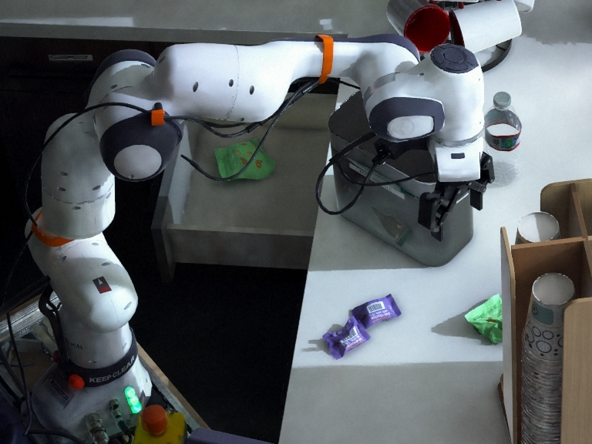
In this picture, how far from the camera is pixel [85, 296]? Tell me briefly.
=> It's roughly 3.15m from the lens.
Say the depth of pixel [432, 408]. Tell me briefly.
=> It's about 3.30m away.
Pixel [445, 100] or pixel [197, 20], which one's closer? Tell me briefly.
=> Pixel [445, 100] is closer.
Please determine how far apart pixel [85, 296] and pixel [371, 362] are. Tell me briefly.
=> ~0.51m
Tell me how far into the scene pixel [337, 51] sits, measured from the camera. Tell me briefly.
=> Roughly 3.09m.
Guess how far pixel [371, 362] is from the lens. Tell me briefly.
=> That's 3.37m.
Estimate how far from the lens pixel [366, 280] is. Tell me briefly.
=> Looks like 3.48m.
